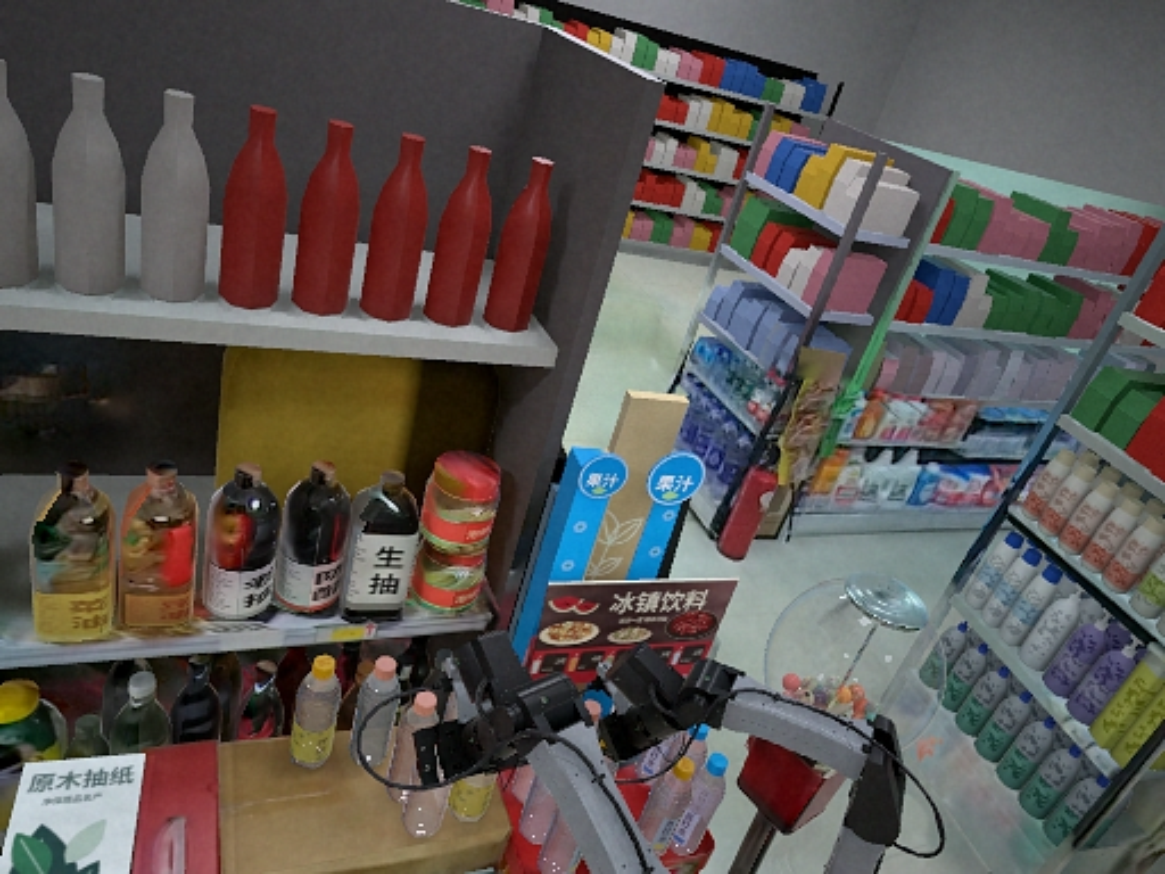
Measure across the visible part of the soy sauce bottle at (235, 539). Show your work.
Real size ≈ 9.5 cm
Edges: (205, 537), (277, 544)
Apparent size = √((277 − 205)² + (544 − 537)²) = 72 px
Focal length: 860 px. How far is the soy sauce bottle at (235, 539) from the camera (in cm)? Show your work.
Depth = focal length × real size ÷ apparent size = 860 × 9.5 ÷ 72 = 113.5 cm
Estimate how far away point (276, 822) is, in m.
1.212
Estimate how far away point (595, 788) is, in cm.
83.8
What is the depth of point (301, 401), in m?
1.267
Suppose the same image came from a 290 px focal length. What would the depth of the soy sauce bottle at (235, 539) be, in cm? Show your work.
Depth = focal length × real size ÷ apparent size = 290 × 9.5 ÷ 72 = 38.3 cm
